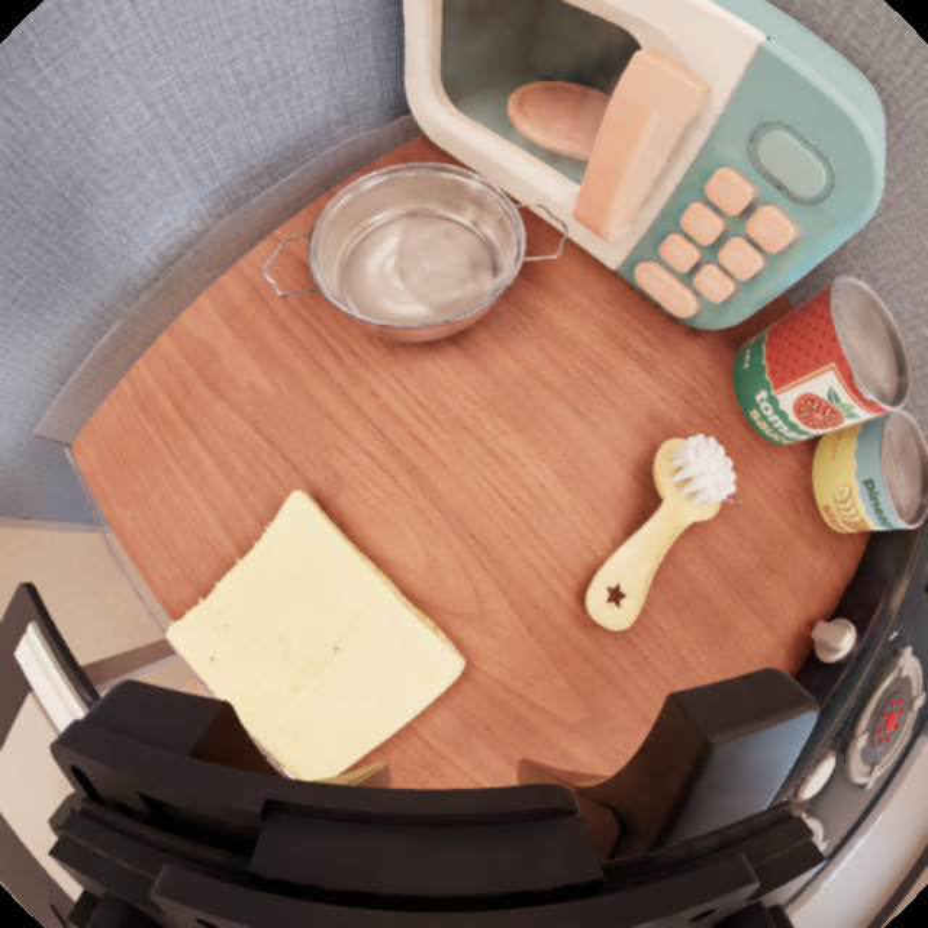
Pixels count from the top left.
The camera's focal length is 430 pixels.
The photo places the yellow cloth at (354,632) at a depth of seventeen centimetres.
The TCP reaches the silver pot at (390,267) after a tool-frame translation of three centimetres to the left, nineteen centimetres up and eleven centimetres forward.
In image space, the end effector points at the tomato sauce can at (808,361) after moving up.
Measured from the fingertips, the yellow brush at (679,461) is fifteen centimetres away.
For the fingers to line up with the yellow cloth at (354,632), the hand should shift four centimetres to the left.
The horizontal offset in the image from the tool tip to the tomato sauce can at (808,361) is sixteen centimetres to the right.
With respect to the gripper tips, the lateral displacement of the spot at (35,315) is twenty-eight centimetres to the left.
